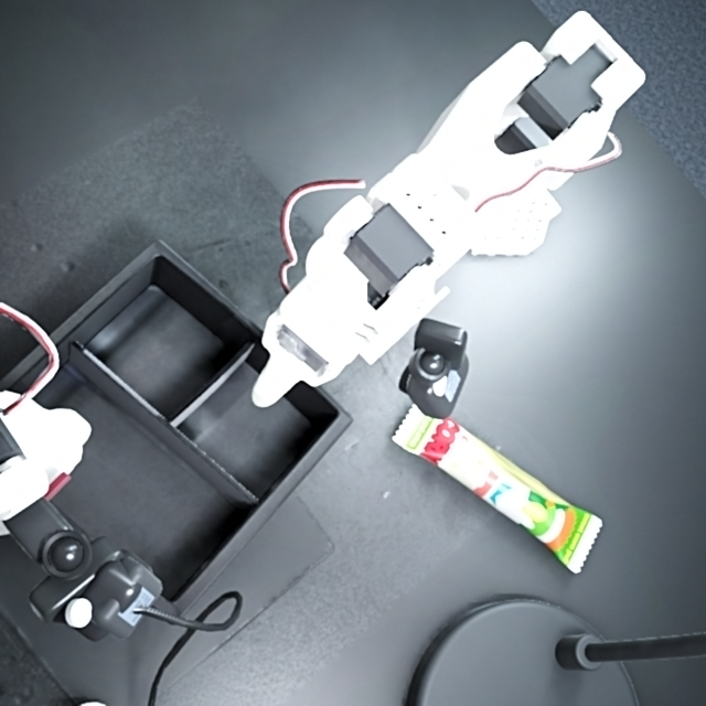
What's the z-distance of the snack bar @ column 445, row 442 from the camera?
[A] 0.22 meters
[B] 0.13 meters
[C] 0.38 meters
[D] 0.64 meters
D
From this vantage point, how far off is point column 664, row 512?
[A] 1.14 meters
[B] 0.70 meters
B
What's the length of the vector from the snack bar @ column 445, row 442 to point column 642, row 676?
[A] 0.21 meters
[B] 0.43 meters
A
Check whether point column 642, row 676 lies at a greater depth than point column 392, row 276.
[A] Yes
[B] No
A
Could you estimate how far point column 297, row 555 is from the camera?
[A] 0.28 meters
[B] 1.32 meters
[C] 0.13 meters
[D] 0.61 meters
D
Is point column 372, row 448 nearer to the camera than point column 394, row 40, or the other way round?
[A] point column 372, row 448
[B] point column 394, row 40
A
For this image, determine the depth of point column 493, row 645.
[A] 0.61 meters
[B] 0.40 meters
A
